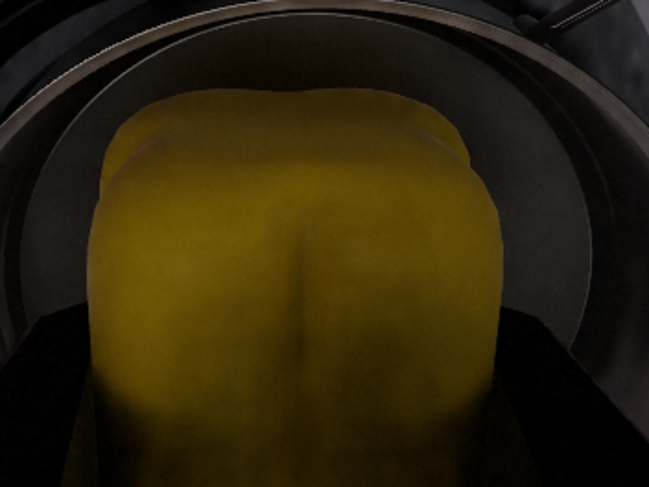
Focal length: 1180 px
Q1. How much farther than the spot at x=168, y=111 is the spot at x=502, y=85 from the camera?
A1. 3.6 cm

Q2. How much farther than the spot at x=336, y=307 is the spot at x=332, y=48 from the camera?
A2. 4.3 cm

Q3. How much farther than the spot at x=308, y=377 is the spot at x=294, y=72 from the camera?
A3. 3.8 cm

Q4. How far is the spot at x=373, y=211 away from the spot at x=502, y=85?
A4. 5.6 cm

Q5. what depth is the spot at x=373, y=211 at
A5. 10.9 cm

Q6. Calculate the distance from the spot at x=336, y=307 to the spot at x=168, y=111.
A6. 2.8 cm

